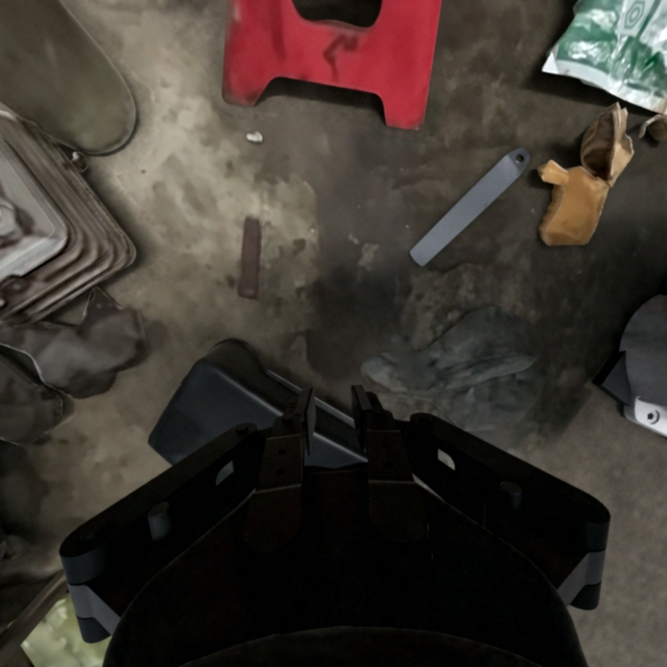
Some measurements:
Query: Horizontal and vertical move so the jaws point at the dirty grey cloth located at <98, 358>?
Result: Left: 22.9 centimetres, up: 0.6 centimetres.
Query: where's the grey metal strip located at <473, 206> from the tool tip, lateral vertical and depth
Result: Right: 15.2 centimetres, up: 16.1 centimetres, forward: 13.3 centimetres.
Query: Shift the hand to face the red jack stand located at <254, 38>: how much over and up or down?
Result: Left: 6.3 centimetres, up: 27.3 centimetres.
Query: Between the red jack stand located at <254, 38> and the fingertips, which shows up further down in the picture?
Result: The fingertips.
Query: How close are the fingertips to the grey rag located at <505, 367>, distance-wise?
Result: 20.7 centimetres.
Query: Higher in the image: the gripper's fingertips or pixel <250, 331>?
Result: Pixel <250, 331>.
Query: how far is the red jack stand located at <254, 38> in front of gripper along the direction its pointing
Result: 9.1 centimetres.
